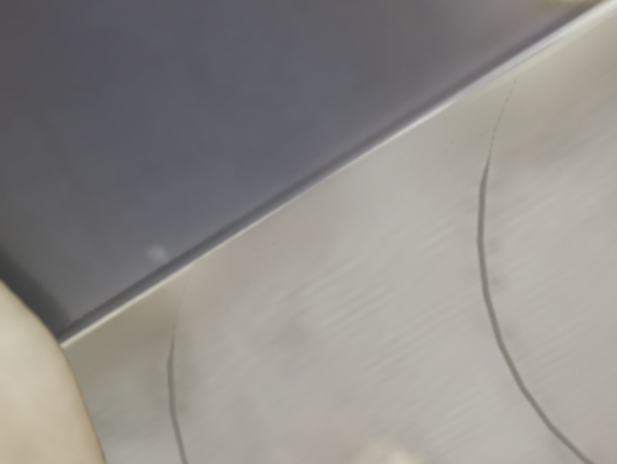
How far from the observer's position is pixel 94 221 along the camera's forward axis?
0.604 feet

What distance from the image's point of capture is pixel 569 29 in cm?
19.1

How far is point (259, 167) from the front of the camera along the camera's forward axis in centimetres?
17.6

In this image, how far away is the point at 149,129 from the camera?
7.06 inches

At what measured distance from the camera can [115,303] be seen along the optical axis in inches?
7.42

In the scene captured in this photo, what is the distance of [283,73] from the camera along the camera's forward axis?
6.80 inches

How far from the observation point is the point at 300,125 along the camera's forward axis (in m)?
0.17

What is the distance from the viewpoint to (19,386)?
0.613ft

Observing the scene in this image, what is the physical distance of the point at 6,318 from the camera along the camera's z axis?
184 millimetres
